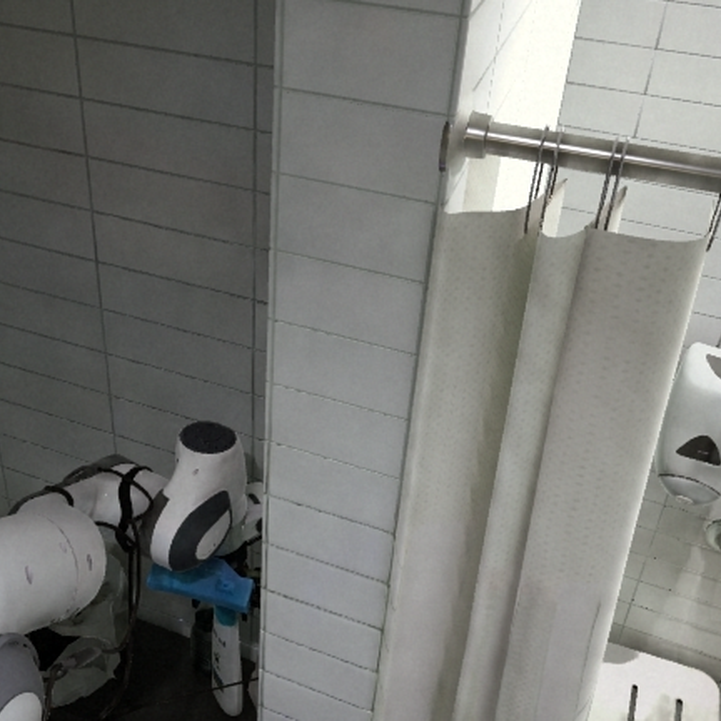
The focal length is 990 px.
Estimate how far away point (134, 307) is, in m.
1.325
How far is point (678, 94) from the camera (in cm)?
158.5
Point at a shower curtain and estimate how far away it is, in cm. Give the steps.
Location: (504, 304)
Edge pixels: (412, 413), (653, 454)
Size in pixels = √((653 - 412)² + (454 - 413)²) = 244 px
Actual size ≈ 20.9 cm
Distance = focal length · actual size / size in pixels = 990 · 20.9 / 244 = 84.8 cm
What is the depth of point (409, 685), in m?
1.103
